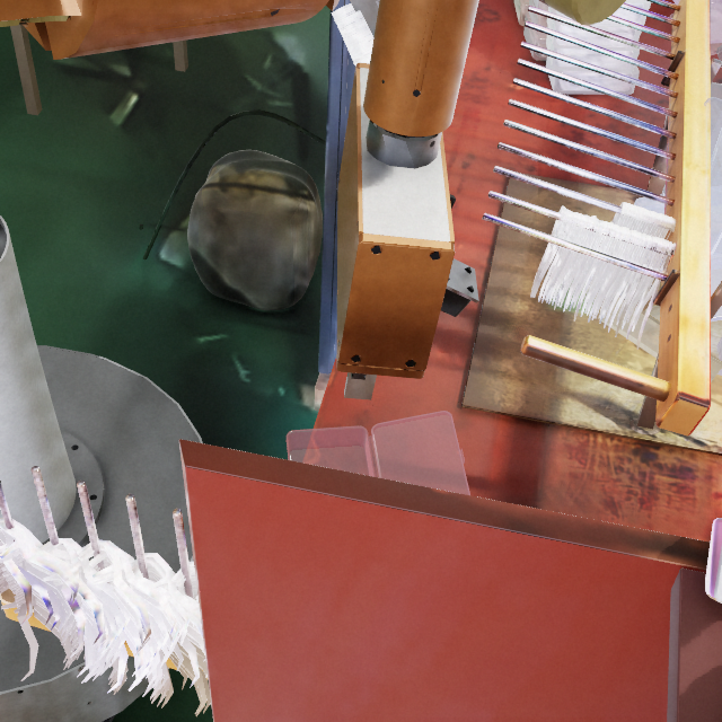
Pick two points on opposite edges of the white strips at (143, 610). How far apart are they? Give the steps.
Physical span ≈ 9.3 cm
Edge pixels: (124, 551), (172, 694)
Span in the image = sqrt((172 - 124)^2 + (694 - 551)^2) = 151 px
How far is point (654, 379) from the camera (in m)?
0.685
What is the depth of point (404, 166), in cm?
55.1
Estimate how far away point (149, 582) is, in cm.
65.1
